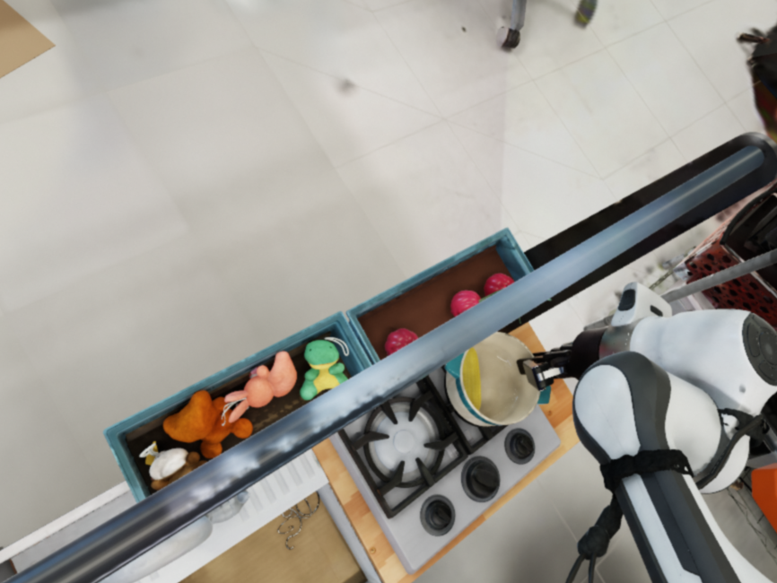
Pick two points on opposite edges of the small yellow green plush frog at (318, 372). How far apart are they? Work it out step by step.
True span ≈ 5.6 cm
Endpoints: (306, 346), (327, 389)
Span in pixels = √((327 - 306)² + (389 - 346)²) = 48 px
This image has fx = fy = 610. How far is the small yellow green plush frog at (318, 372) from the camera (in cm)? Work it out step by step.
Depth = focal length · true span / span in pixels = 610 · 5.6 / 48 = 71.2 cm
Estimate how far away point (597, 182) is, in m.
1.956
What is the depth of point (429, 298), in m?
0.775
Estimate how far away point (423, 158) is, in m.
1.728
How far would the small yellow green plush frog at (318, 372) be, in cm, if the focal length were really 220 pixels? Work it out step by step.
Depth = focal length · true span / span in pixels = 220 · 5.6 / 48 = 25.7 cm
